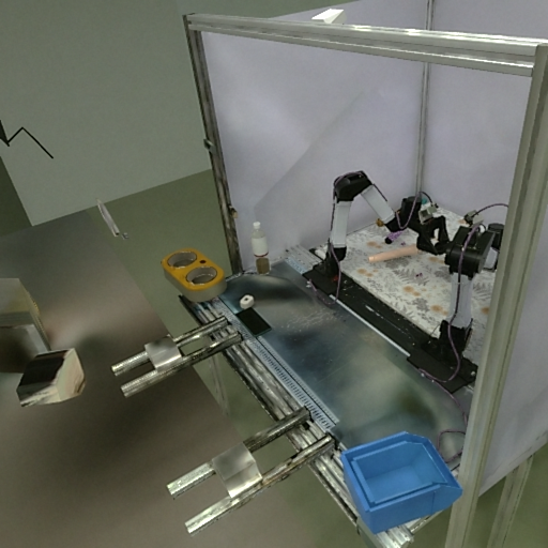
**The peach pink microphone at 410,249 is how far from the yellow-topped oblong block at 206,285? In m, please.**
Approx. 0.86 meters.

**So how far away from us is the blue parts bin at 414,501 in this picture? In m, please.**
Approx. 1.06 meters.

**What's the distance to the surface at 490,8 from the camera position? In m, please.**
Approx. 1.77 meters.

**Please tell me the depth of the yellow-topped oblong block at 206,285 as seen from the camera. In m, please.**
Approx. 1.88 meters.

